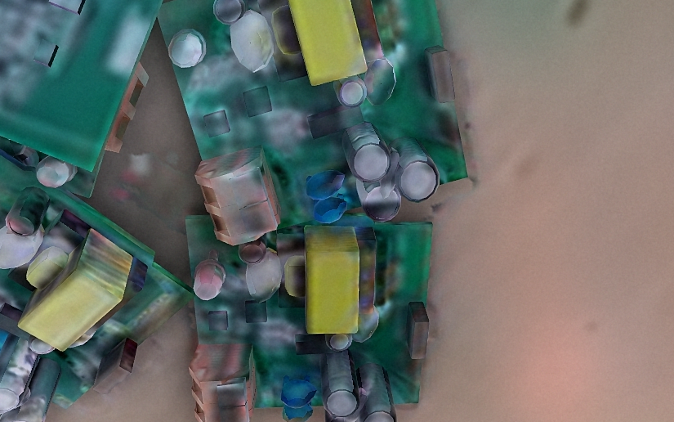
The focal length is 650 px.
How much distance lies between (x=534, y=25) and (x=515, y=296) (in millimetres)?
56

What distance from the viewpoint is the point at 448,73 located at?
11.0 centimetres

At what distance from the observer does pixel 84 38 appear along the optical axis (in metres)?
0.091

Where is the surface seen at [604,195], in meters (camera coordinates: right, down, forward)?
(0.054, -0.003, 0.132)

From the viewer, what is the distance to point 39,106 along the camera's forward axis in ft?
0.291

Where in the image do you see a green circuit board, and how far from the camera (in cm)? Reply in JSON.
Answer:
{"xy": [279, 343], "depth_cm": 13.8}

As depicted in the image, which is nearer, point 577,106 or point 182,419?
point 577,106

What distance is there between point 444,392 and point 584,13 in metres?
0.086

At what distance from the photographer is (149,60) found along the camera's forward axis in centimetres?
11.9

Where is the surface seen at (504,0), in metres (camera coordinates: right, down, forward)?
(0.030, -0.038, 0.118)

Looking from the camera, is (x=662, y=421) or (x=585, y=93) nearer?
(x=585, y=93)

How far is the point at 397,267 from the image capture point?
132mm

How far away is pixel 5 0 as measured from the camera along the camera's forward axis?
0.090 m

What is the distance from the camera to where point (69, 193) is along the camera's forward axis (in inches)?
4.59

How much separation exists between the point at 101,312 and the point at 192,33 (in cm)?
5.0

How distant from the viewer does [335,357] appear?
134mm

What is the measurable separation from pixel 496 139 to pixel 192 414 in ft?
0.296

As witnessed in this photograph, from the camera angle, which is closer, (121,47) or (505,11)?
(121,47)
